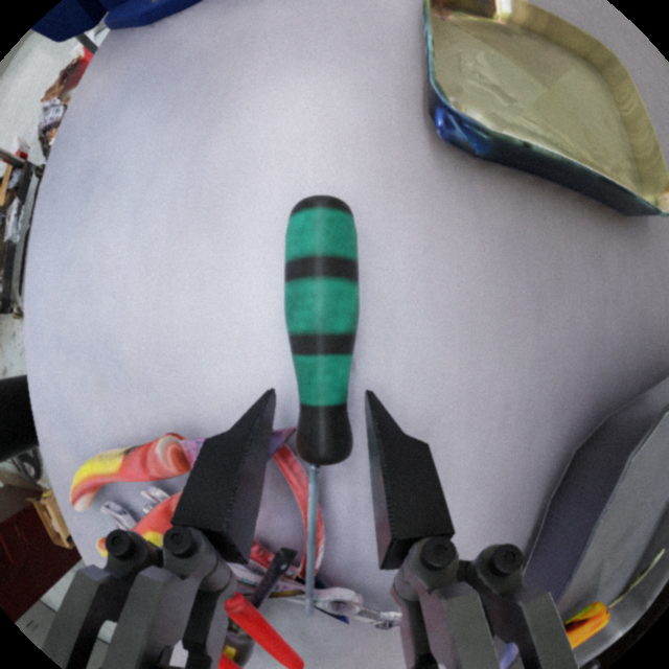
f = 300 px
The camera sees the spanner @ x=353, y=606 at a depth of 0.103 meters.
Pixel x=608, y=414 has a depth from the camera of 0.124 meters.
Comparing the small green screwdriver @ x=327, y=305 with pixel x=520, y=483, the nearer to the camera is the small green screwdriver @ x=327, y=305.
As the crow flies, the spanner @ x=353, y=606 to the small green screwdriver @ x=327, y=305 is 0.144 meters.
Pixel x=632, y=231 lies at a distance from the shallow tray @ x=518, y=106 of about 0.114 meters.
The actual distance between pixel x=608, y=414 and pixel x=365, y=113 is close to 0.223 meters.
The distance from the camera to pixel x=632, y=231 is 0.120 meters.
